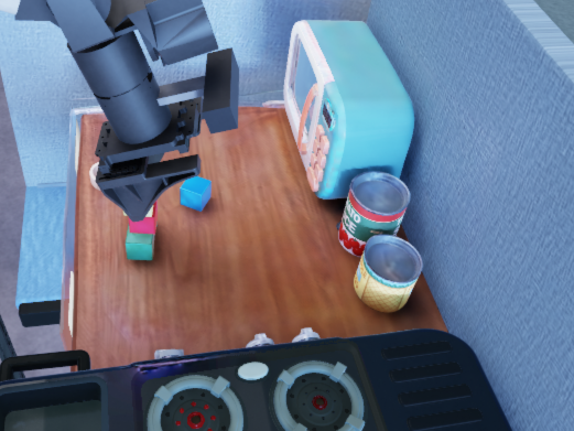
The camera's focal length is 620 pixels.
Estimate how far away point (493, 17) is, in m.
0.556
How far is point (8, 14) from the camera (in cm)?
94.3
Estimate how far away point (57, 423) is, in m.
0.566
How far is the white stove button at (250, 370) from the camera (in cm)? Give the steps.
True span ~ 2.9 cm
Edges: (238, 373), (268, 368)
Span in pixels = sqrt((268 - 238)**2 + (373 - 368)**2) = 30 px
Depth = focal length * true span / span in pixels = 620 * 2.9 / 30 = 59.9 cm
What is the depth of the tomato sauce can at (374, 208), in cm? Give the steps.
True span ~ 10.3 cm
Edges: (358, 256), (386, 173)
Span in pixels = sqrt((386 - 358)**2 + (256 - 173)**2) = 88 px
Depth = focal length * true span / span in pixels = 620 * 10.3 / 88 = 72.6 cm
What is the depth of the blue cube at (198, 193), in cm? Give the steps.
True span ~ 4.2 cm
Edges: (179, 187), (210, 197)
Span in pixels = sqrt((210 - 179)**2 + (197 - 187)**2) = 33 px
Depth = focal length * true span / span in pixels = 620 * 4.2 / 33 = 78.9 cm
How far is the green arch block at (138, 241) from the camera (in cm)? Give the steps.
True span ~ 3.2 cm
Edges: (125, 241), (154, 243)
Span in pixels = sqrt((154 - 125)**2 + (243 - 241)**2) = 29 px
Depth = focal length * true span / span in pixels = 620 * 3.2 / 29 = 68.4 cm
